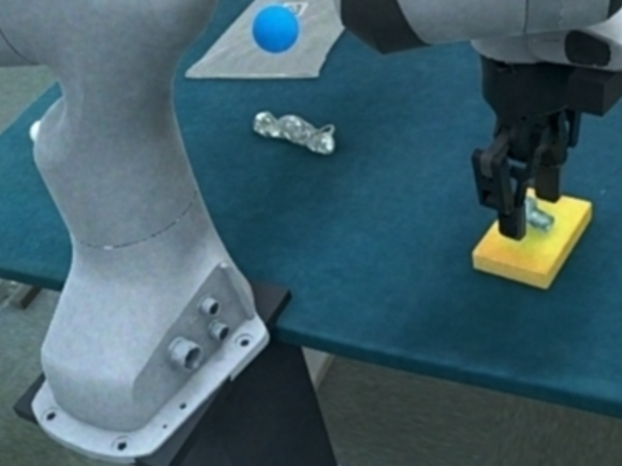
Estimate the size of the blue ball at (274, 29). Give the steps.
Actual size ≈ 6.2 cm
Edge pixels: (258, 46), (292, 12)
Size in the image = sqrt((292 - 258)^2 + (46 - 12)^2) = 48 px
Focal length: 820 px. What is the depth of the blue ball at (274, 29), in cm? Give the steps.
Depth = focal length * actual size / size in the image = 820 * 6.2 / 48 = 105.9 cm
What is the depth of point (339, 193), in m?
0.855
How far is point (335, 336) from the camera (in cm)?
70.9
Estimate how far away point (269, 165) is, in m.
0.921
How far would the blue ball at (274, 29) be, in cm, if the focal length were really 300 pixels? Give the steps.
Depth = focal length * actual size / size in the image = 300 * 6.2 / 48 = 38.8 cm
